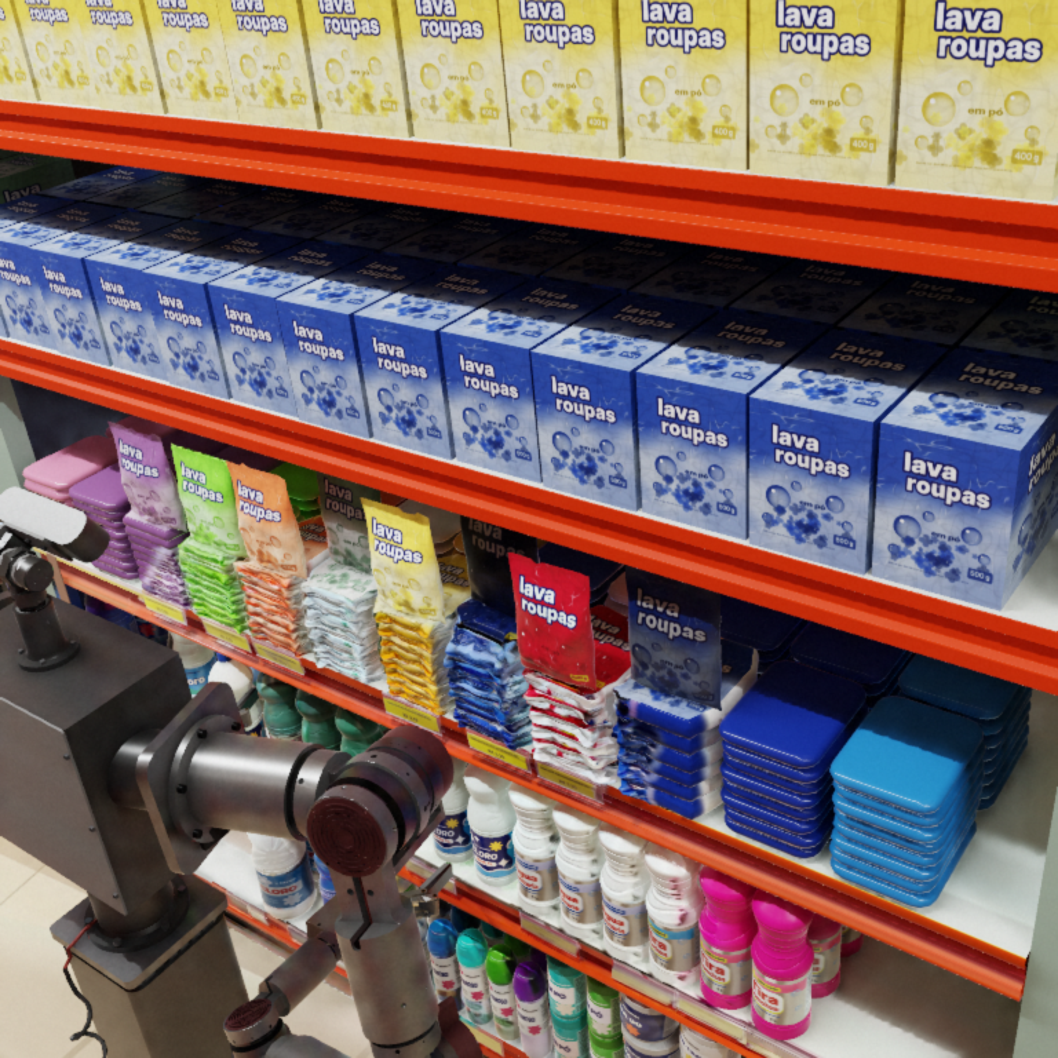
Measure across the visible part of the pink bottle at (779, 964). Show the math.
Actual span ≈ 7.7 cm
Edge pixels: (752, 964), (812, 964)
Apparent span = 812 − 752 = 60 px
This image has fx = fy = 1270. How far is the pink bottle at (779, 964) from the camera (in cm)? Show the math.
Distance = focal length × actual span / apparent span = 1270 × 7.7 / 60 = 163.0 cm
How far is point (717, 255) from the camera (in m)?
1.615
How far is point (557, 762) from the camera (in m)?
1.704
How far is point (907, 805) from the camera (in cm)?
137.3
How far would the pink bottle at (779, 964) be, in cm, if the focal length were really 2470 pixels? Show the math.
Distance = focal length × actual span / apparent span = 2470 × 7.7 / 60 = 317.0 cm
